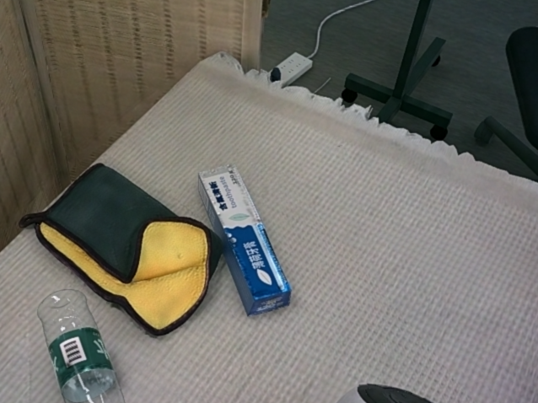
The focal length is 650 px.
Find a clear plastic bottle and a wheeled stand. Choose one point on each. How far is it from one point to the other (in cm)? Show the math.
Clear plastic bottle: at (63, 309), depth ≈ 76.7 cm
Wheeled stand: at (400, 103), depth ≈ 207.9 cm
Difference across the image ≈ 87.7 cm
Depth difference = 207.9 - 76.7 = 131.2 cm
Total distance = sqrt(difference across the image^2 + depth difference^2) = sqrt(87.7^2 + 131.2^2) = 157.8 cm
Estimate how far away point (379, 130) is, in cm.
107.5
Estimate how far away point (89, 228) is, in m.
0.893
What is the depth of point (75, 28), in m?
1.275
